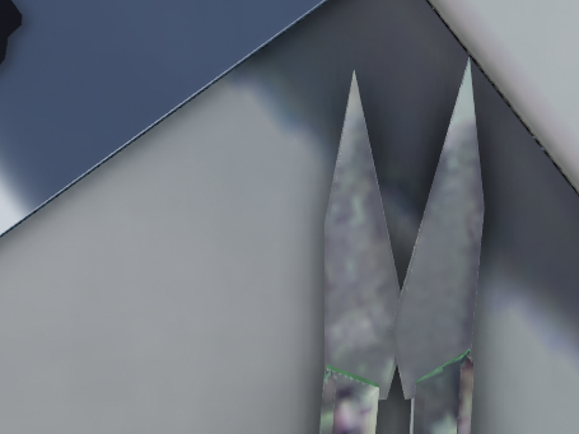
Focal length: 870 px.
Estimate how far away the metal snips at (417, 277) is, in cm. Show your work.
Physical span: about 1.9 cm
Opposite edges: (324, 274), (476, 280)
Span in pixels = sqrt((476 - 324)^2 + (280 - 274)^2) = 152 px
Depth = focal length * physical span / span in pixels = 870 * 1.9 / 152 = 10.9 cm
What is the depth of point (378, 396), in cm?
10.9
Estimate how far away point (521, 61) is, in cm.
11.7
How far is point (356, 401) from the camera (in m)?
0.108
